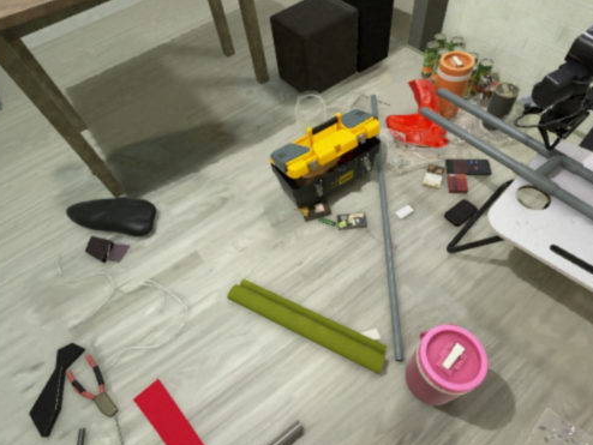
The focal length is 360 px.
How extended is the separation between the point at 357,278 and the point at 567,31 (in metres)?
1.10

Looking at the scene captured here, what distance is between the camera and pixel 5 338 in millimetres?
1145

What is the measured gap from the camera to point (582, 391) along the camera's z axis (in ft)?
2.95

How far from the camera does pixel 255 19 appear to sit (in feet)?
4.90

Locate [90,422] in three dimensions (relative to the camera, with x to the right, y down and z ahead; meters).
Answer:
(-0.563, 0.548, 0.981)

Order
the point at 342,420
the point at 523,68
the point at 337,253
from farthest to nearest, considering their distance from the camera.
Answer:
the point at 523,68 → the point at 337,253 → the point at 342,420

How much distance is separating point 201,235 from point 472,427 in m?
0.98

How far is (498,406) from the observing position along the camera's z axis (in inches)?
35.48

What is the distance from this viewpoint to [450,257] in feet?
3.72

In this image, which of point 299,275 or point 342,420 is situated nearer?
point 342,420

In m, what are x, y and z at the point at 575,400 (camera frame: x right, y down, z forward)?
(0.687, 0.437, 0.891)

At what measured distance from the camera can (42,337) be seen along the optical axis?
1134 mm

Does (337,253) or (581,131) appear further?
(581,131)

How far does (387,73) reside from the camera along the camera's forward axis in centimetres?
167.4

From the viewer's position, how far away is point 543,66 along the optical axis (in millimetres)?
1332

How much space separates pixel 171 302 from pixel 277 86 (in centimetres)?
111.2

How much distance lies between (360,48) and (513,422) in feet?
4.82
